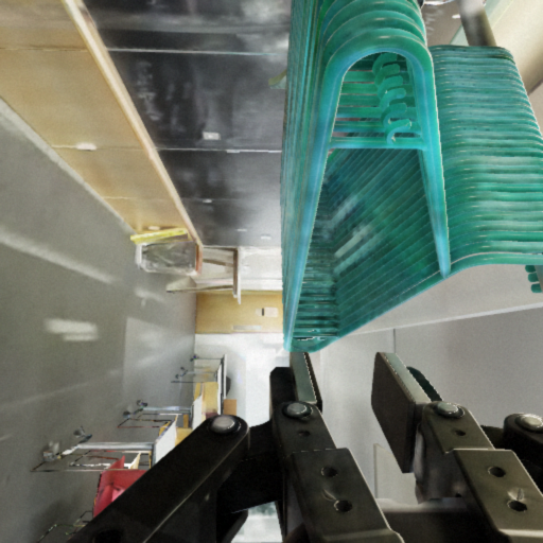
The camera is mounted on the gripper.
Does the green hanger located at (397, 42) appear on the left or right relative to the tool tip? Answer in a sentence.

To reach the green hanger located at (397, 42), the hand has to go right.

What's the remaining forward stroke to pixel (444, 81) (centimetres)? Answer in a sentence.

The forward offset of pixel (444, 81) from the gripper's fingertips along the tool axis is 30.3 centimetres.

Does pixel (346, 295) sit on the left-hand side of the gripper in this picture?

No.

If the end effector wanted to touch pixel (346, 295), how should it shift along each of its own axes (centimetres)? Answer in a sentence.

In the end effector's frame, the offset from the fingertips to pixel (346, 295) is 7.0 centimetres to the right, 6.8 centimetres down and 32.4 centimetres forward.

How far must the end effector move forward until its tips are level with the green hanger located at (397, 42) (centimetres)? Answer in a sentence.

Along the gripper's pointing direction, the green hanger located at (397, 42) lies ahead of the fingertips by 4.5 centimetres.

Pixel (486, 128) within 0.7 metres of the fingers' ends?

Yes.

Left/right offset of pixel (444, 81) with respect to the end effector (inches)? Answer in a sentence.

The lateral move that lines the hand up with pixel (444, 81) is 5.9 inches to the right.

